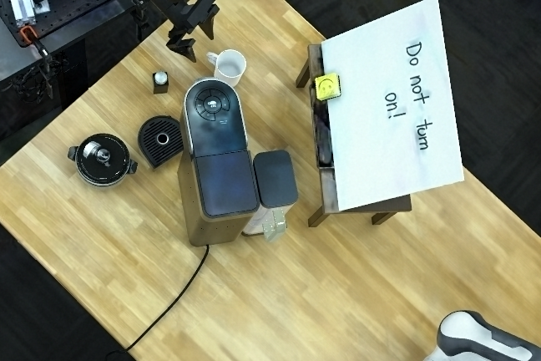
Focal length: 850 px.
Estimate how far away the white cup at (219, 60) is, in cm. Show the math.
Actual size ≈ 10.1 cm
Endpoints: (207, 53), (242, 73)
Size in the image = √((242 - 207)² + (73 - 53)²) = 40 px
Distance from the camera = focal length · actual size / size in the image = 850 · 10.1 / 40 = 214.6 cm
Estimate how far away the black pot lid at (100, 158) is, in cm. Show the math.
Actual size ≈ 12.1 cm
Endpoints: (76, 158), (129, 158)
Size in the image = 129 - 76 = 53 px
Distance from the camera = focal length · actual size / size in the image = 850 · 12.1 / 53 = 194.1 cm
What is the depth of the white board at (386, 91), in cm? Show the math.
Actual size ≈ 39.4 cm
Endpoints: (376, 20), (401, 195)
Size in the image = √((401 - 376)² + (195 - 20)²) = 177 px
Distance from the camera = focal length · actual size / size in the image = 850 · 39.4 / 177 = 189.2 cm
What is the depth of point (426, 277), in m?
2.050
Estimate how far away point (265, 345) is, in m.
1.958
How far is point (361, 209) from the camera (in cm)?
186.6
